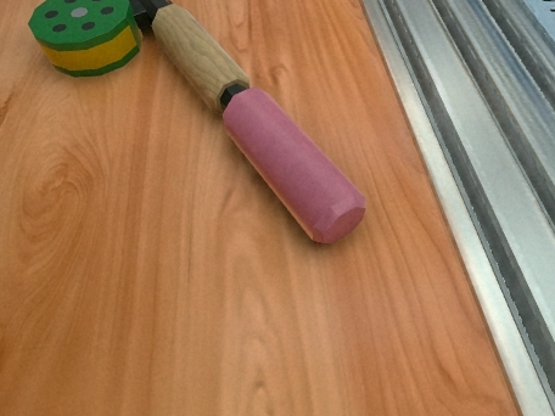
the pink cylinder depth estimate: 0.140m
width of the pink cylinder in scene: 0.025m
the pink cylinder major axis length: 0.077m
